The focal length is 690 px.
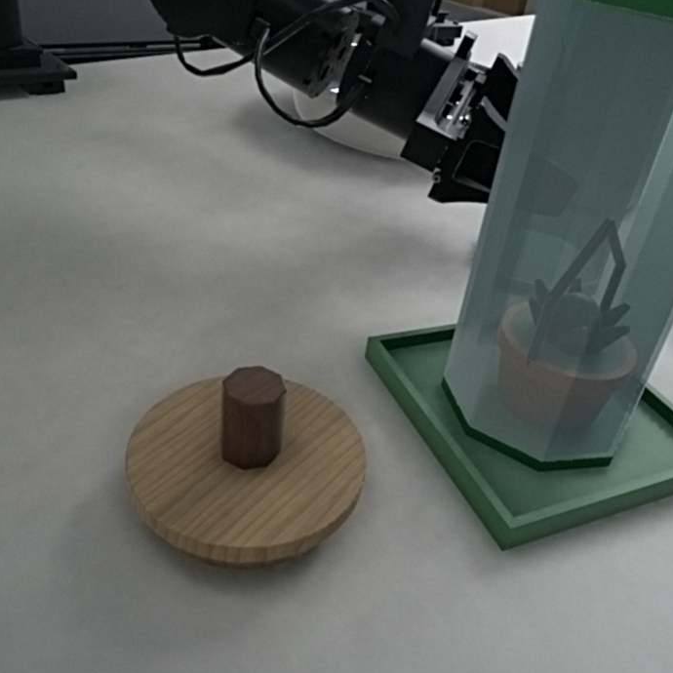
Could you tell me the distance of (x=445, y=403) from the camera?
300mm

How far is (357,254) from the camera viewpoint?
16.32 inches

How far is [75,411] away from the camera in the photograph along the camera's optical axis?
0.28 m

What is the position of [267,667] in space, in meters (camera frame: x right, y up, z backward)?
(-0.020, -0.094, -0.204)

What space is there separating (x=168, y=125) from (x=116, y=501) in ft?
1.29

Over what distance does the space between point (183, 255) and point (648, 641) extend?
0.29 metres

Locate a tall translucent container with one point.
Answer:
[635,111]

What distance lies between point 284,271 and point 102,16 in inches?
27.90

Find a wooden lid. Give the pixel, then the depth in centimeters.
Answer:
(260, 503), 22.4 centimeters

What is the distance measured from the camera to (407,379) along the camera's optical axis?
11.78 inches

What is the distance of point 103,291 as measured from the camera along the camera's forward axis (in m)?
0.35

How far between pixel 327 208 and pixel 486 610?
0.983ft

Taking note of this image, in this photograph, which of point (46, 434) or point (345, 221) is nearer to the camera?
point (46, 434)

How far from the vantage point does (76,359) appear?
30.4 cm

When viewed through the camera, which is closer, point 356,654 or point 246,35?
point 356,654

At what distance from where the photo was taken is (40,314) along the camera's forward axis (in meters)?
0.33

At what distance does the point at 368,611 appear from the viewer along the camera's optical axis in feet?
0.73

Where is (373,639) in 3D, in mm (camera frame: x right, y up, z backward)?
(11, -91, -214)

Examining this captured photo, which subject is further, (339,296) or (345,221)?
(345,221)
